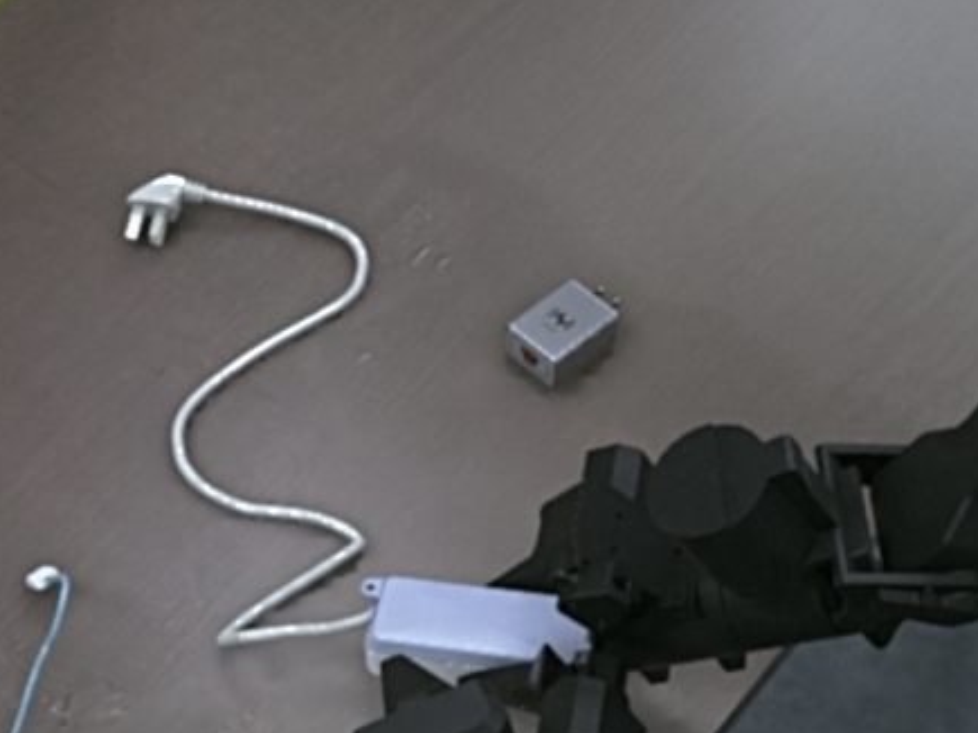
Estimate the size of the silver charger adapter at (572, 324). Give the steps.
True size ≈ 5.9 cm
Edge pixels: (520, 364), (602, 302)
Size in the image = sqrt((602 - 520)^2 + (364 - 302)^2) = 103 px
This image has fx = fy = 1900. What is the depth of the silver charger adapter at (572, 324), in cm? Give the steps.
Depth = focal length * true size / size in the image = 1900 * 5.9 / 103 = 108.8 cm
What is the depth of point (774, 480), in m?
0.808
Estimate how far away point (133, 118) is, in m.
1.275
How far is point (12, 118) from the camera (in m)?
1.286
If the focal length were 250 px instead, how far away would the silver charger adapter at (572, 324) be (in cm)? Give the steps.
Depth = focal length * true size / size in the image = 250 * 5.9 / 103 = 14.3 cm
